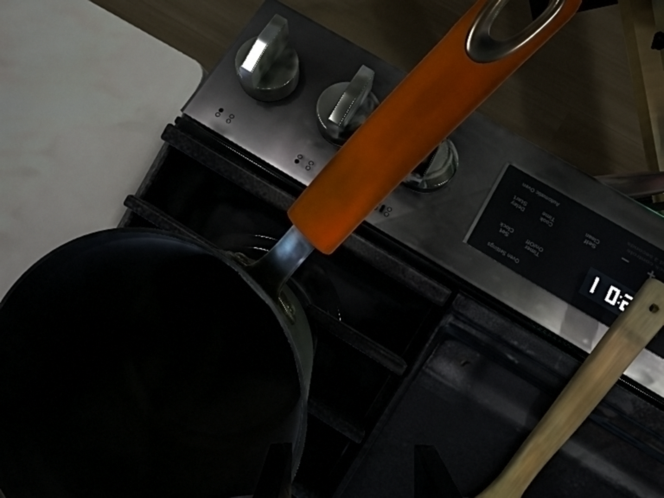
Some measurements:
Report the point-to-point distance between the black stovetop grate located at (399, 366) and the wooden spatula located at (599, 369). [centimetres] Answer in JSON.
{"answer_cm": 13.9}

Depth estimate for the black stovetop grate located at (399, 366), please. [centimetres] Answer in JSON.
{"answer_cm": 29.6}

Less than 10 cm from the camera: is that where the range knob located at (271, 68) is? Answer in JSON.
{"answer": false}

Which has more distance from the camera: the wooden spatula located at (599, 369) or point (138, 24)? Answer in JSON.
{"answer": "point (138, 24)"}

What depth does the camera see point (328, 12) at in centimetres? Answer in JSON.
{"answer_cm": 124.7}

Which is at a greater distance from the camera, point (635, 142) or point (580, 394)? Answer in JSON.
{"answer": "point (635, 142)"}

